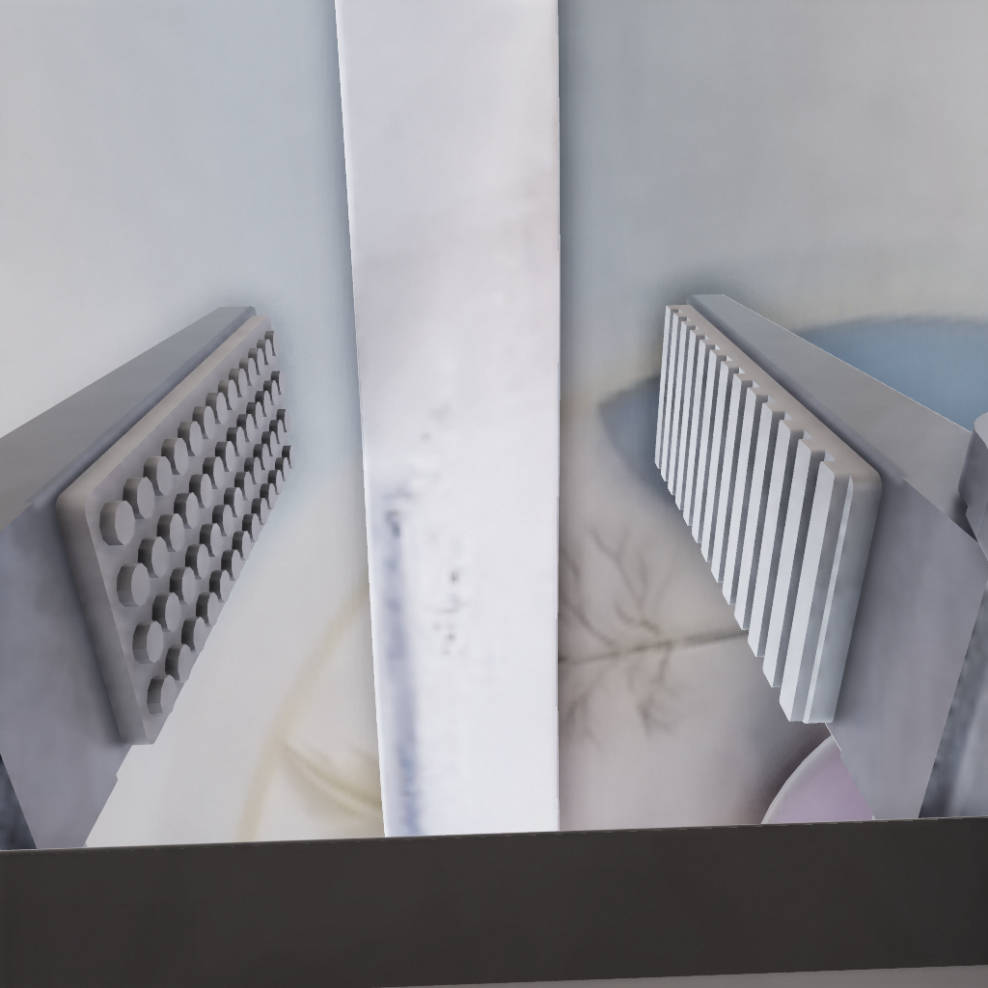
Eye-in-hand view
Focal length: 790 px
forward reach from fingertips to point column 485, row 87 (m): 0.005
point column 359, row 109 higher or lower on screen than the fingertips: higher
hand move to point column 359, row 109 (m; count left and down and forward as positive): [0.014, -0.034, 0.005]
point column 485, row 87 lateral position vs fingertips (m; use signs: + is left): -0.002
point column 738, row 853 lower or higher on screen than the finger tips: lower
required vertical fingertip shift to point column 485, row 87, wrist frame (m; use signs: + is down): -0.036
